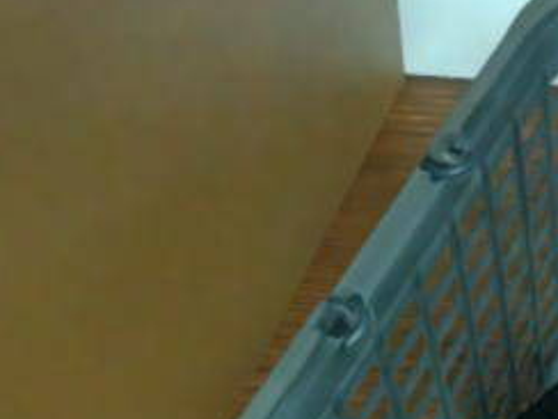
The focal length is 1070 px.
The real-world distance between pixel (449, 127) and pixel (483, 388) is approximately 15.7 cm.
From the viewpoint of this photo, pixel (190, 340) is 66.2 cm away.
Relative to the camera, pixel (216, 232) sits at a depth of 67.2 cm.
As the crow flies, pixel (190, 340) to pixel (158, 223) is 9.2 cm.
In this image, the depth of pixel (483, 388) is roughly 56.1 cm.
